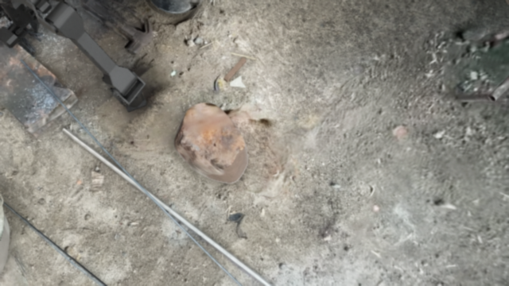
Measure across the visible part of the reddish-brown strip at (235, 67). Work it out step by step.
Real size: about 10.2 cm
Opposite edges: (225, 80), (245, 58)
Size in pixels = sqrt((245 - 225)^2 + (80 - 58)^2) = 30 px
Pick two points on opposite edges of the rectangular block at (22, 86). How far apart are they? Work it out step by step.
Real size: about 16.7 cm
Opposite edges: (3, 106), (43, 66)
Size in pixels = sqrt((43 - 3)^2 + (106 - 66)^2) = 57 px
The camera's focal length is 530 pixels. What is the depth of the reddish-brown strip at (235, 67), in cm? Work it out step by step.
Depth = focal length * real size / size in pixels = 530 * 10.2 / 30 = 180.2 cm
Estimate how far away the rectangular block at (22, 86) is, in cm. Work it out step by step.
Depth = focal length * real size / size in pixels = 530 * 16.7 / 57 = 155.3 cm
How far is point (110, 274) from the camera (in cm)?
150.5
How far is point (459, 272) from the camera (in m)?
1.573
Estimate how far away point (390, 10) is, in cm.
182.5
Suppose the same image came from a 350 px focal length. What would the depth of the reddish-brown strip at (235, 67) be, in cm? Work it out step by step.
Depth = focal length * real size / size in pixels = 350 * 10.2 / 30 = 119.0 cm
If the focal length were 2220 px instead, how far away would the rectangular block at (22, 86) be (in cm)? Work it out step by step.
Depth = focal length * real size / size in pixels = 2220 * 16.7 / 57 = 650.4 cm
